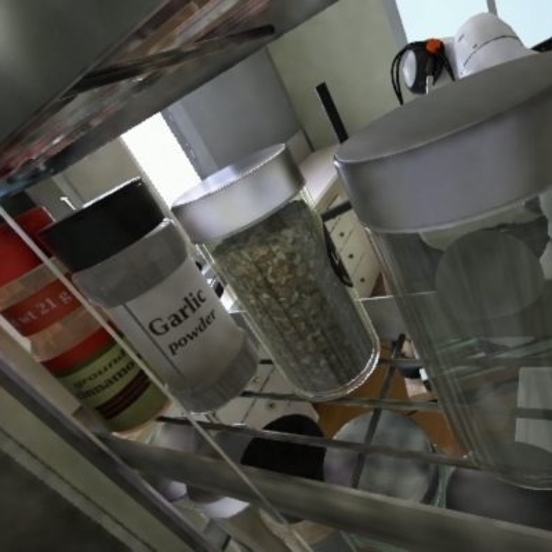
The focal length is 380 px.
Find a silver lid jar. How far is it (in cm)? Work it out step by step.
Position in the image: (318, 337)
Opposite edges: (251, 330), (349, 277)
Apparent size = √((349 - 251)² + (330 - 277)²) = 111 px
Actual size ≈ 4.0 cm
Depth = focal length × actual size / apparent size = 380 × 4.0 / 111 = 13.7 cm
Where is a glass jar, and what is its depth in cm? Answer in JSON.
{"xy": [501, 351], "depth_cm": 7.1}
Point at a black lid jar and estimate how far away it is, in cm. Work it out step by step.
Position in the image: (180, 324)
Opposite edges: (136, 348), (216, 295)
Apparent size = √((216 - 136)² + (348 - 295)²) = 96 px
Actual size ≈ 4.0 cm
Depth = focal length × actual size / apparent size = 380 × 4.0 / 96 = 15.8 cm
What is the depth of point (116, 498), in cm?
22.0
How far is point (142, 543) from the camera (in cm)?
23.0
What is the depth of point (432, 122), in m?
0.06
